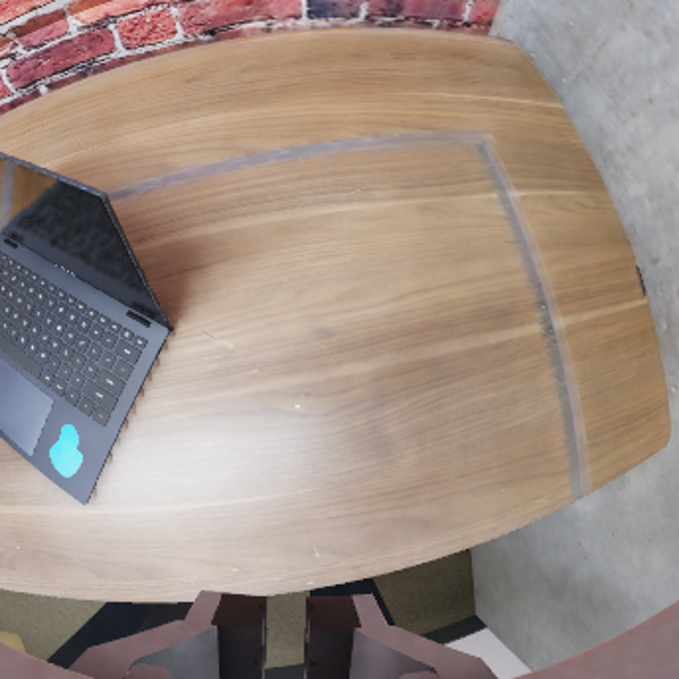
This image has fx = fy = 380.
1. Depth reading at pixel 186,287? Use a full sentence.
The image puts pixel 186,287 at a depth of 14.6in.
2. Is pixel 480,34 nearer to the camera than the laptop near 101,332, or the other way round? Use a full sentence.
Between the laptop near 101,332 and pixel 480,34, the one closer to the camera is the laptop near 101,332.
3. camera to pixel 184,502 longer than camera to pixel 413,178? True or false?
false
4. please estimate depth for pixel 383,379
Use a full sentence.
Measured from the camera, pixel 383,379 is 15.0in away.
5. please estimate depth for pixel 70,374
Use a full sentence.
Measured from the camera, pixel 70,374 is 12.9in away.
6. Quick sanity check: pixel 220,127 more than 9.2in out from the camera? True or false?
true
